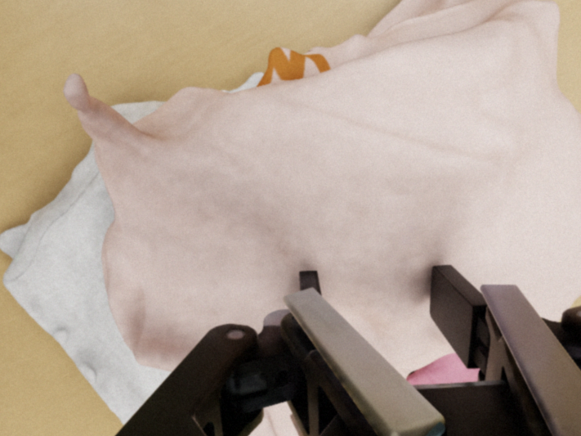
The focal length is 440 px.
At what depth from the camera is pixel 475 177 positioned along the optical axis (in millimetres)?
150

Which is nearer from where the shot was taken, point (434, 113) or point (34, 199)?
point (434, 113)

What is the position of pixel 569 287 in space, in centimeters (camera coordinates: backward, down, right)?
(-19.4, 3.1, 12.5)

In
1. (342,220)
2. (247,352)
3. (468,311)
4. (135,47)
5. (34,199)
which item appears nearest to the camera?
(247,352)

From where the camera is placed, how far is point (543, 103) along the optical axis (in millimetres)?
162

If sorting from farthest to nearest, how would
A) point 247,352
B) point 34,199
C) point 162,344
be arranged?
point 34,199
point 162,344
point 247,352

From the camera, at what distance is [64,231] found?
0.24 m

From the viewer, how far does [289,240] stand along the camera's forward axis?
0.16 m

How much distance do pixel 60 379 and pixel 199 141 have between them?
244 millimetres

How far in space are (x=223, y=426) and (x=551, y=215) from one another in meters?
0.15

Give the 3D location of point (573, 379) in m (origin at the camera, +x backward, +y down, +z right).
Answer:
(-0.078, 0.030, 0.052)

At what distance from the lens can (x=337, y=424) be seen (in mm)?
84

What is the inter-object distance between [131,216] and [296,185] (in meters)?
0.07

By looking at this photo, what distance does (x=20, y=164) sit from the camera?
27.2 cm

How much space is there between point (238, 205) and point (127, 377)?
0.18 m

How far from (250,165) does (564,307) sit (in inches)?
6.50

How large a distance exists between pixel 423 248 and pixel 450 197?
0.071 feet

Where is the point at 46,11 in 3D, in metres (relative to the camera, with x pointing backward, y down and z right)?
(-0.252, -0.113, -0.134)

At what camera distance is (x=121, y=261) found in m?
0.18

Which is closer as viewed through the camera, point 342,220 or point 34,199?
point 342,220

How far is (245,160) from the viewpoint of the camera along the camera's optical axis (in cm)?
14.9

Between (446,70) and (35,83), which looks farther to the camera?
(35,83)

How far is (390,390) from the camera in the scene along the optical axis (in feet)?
0.25
